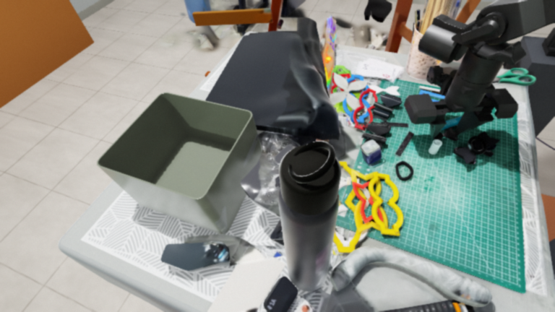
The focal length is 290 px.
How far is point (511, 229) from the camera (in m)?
0.498
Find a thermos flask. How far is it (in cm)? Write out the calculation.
Location: (302, 245)
Opposite edges: (283, 239), (332, 243)
Apparent size = √((332 - 283)² + (243 - 239)²) = 49 px
Physical size ≈ 5.8 cm
Distance = focal length · physical size / apparent size = 290 · 5.8 / 49 = 34.3 cm
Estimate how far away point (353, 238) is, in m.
0.501
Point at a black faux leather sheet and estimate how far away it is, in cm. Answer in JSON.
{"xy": [280, 69], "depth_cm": 68.4}
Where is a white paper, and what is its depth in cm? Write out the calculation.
Location: (249, 277)
Opposite edges: (229, 276), (264, 299)
Apparent size = √((264 - 229)² + (299 - 276)²) = 42 px
Physical size ≈ 6.8 cm
Distance = focal length · physical size / apparent size = 290 · 6.8 / 42 = 47.0 cm
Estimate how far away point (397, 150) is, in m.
0.619
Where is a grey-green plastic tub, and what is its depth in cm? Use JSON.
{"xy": [166, 155], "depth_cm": 64.9}
